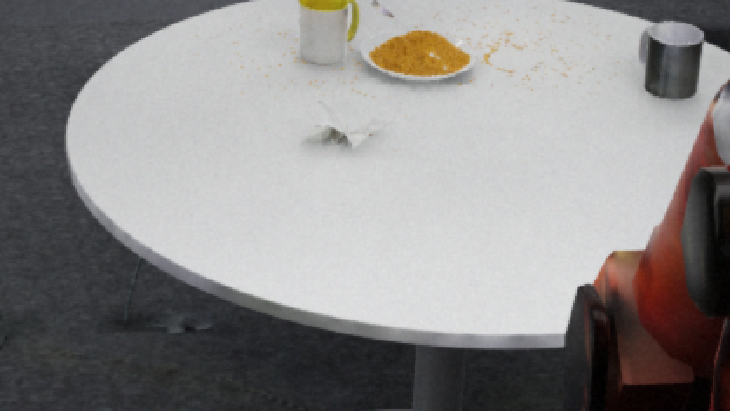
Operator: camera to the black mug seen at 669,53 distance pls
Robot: 4.20m.
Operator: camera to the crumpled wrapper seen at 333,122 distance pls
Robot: 4.00m.
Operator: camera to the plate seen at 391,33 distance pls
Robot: 4.37m.
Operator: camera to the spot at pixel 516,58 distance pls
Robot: 4.36m.
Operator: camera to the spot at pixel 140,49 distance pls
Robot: 4.31m.
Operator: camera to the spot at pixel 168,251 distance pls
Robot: 3.71m.
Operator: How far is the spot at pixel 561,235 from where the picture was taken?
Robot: 3.81m.
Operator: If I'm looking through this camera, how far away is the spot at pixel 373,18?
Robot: 4.47m.
